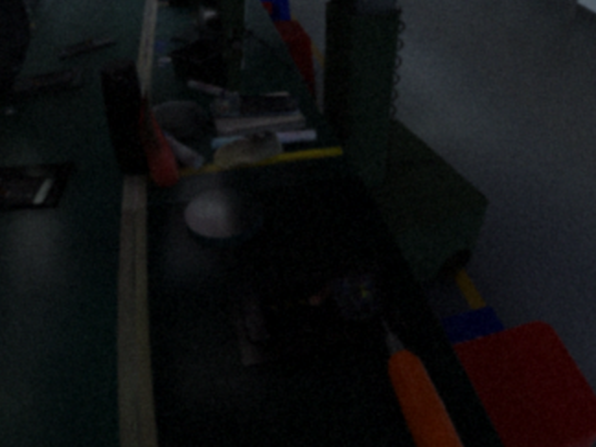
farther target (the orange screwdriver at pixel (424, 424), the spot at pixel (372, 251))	the spot at pixel (372, 251)
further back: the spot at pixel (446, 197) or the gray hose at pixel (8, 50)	the spot at pixel (446, 197)
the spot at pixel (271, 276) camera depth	65.5 centimeters
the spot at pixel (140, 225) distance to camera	72.5 centimeters
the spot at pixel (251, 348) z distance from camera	56.2 centimeters
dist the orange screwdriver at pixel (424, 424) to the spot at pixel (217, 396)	22.0 centimeters
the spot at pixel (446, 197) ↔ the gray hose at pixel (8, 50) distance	123.4 centimeters
